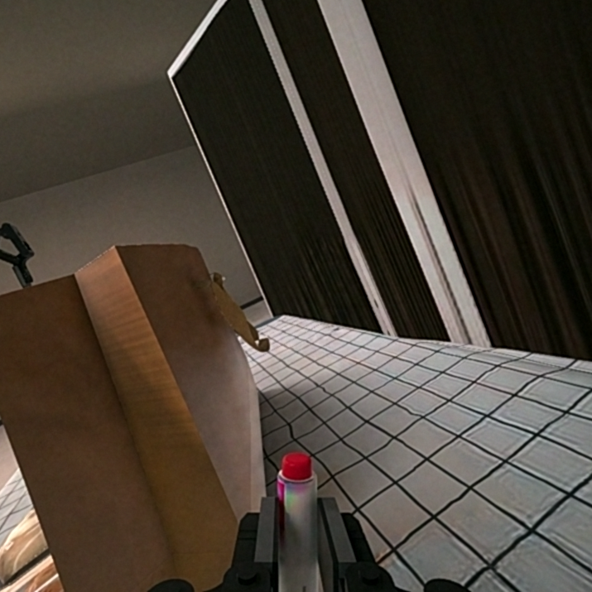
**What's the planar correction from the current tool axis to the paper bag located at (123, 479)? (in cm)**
left 10.9; down 3.1

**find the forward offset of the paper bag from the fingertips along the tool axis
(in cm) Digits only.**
10.9

